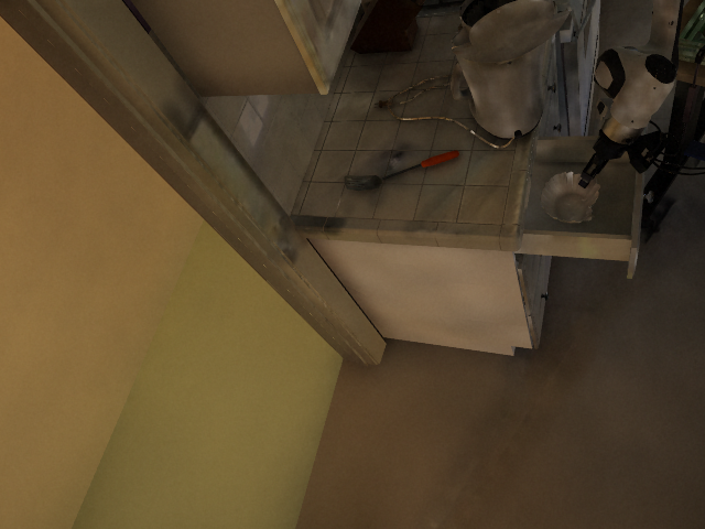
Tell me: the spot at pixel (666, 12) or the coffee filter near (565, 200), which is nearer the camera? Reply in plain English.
The closer one is the spot at pixel (666, 12).
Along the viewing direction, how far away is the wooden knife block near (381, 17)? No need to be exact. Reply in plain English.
The camera is 1.7 m from the wooden knife block near (381, 17).
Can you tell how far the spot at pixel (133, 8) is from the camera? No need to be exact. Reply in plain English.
The depth is 1.1 m.
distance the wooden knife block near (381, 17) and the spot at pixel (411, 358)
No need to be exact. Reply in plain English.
It comes to 1.3 m.
